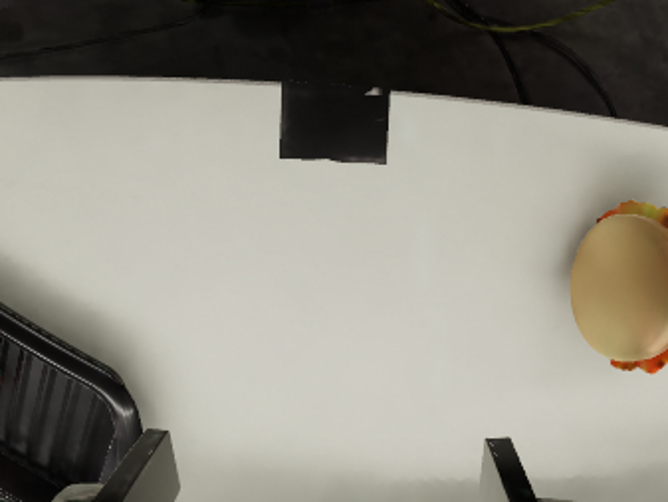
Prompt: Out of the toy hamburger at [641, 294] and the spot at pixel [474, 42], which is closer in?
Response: the toy hamburger at [641, 294]

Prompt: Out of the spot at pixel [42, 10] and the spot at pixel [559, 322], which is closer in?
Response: the spot at pixel [559, 322]

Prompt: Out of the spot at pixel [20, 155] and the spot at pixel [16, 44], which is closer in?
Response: the spot at pixel [20, 155]

